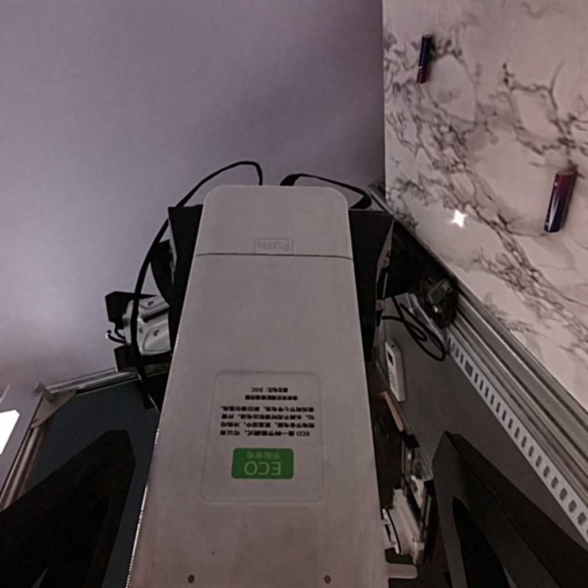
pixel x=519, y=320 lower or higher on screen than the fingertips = Higher
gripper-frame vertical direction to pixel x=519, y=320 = Down
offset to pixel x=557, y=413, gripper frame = Right 240 mm, down 176 mm, forward 167 mm
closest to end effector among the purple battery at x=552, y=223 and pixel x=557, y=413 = The purple battery at x=552, y=223
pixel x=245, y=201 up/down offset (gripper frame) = Up 45 mm
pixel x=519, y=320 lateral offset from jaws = Right 216 mm
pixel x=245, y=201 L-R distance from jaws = Left 15 mm
